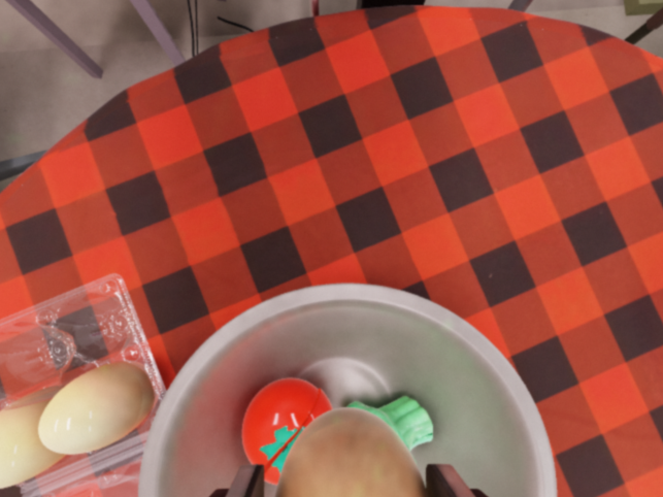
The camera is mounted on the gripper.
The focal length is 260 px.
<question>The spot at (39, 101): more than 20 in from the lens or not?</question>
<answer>yes</answer>
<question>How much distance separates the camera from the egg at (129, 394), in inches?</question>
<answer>~5.6 in</answer>
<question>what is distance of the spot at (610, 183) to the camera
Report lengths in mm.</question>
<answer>~221 mm</answer>
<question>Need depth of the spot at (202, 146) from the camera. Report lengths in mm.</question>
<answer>~209 mm</answer>
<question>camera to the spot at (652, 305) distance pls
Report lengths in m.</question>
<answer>~0.210 m</answer>
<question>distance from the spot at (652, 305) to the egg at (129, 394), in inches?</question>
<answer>~14.7 in</answer>
